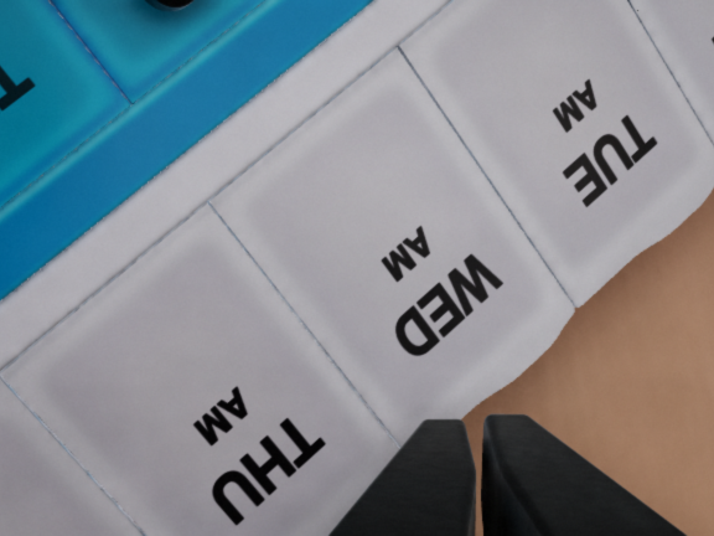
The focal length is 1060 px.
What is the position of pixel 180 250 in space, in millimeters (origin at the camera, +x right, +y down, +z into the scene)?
(-18, -2, 106)

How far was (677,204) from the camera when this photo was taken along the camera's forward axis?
5.01 inches

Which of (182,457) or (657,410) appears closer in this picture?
(182,457)

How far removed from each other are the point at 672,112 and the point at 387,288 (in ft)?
0.134

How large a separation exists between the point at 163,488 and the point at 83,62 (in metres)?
0.043

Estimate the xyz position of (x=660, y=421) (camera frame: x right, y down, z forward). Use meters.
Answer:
(0.042, 0.021, 0.149)

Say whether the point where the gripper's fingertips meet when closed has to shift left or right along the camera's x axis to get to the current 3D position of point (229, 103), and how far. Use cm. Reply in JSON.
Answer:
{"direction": "left", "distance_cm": 2.4}

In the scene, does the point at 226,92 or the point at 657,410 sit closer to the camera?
the point at 226,92

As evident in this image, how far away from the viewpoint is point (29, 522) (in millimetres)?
103

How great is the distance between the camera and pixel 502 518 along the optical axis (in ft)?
0.288

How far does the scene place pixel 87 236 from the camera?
0.103 metres

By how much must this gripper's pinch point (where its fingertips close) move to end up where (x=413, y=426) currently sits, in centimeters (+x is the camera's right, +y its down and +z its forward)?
(-0.5, -0.2, 1.2)

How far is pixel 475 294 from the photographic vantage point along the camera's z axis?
119 millimetres

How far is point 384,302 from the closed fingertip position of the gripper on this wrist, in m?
0.020

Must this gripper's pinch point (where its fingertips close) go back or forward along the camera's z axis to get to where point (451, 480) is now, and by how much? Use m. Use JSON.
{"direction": "back", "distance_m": 0.019}

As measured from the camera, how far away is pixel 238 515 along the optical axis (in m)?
0.111

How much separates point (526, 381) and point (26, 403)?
75mm

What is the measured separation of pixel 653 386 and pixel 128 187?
0.275ft

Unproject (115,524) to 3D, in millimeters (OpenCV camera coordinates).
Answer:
(-24, 26, 106)

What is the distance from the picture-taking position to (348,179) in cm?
11.2

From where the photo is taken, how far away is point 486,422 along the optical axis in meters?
0.100

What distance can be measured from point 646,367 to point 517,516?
76 millimetres

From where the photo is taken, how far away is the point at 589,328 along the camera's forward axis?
0.507 ft

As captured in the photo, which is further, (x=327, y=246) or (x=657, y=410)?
(x=657, y=410)
